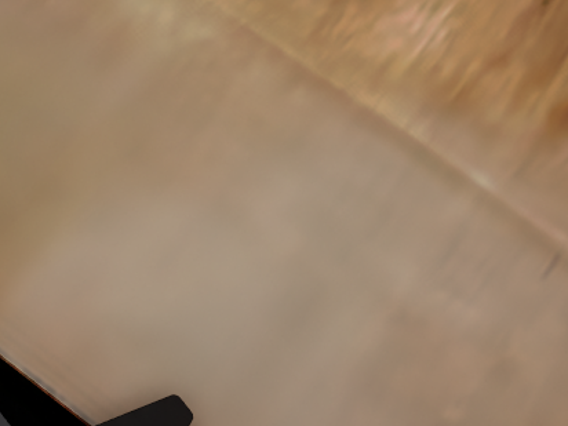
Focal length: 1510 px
Q: How far off is the point at (144, 13) from whoever took this picture in cm?
A: 58.5 cm
Q: how far away is the point at (458, 192) from the camera in this shot
[cm]
A: 58.4 cm
Q: How much distance lies between the point at (355, 315) and the point at (436, 134), point to point in cm?
A: 8.5 cm
Q: I want to know how far the point at (335, 25) is from the point at (144, 13). [cm]
A: 7.7 cm
Q: Give the depth of the point at (137, 144) relative to the camera. [cm]
A: 56.2 cm
Q: What's the distance from my viewpoint to the point at (211, 171) in cm?
A: 56.4 cm
Q: For this image, determine the depth of the point at (355, 315). [cm]
A: 55.4 cm
Q: If I'm looking through this camera, how far away is the point at (335, 25) in cm?
A: 60.2 cm
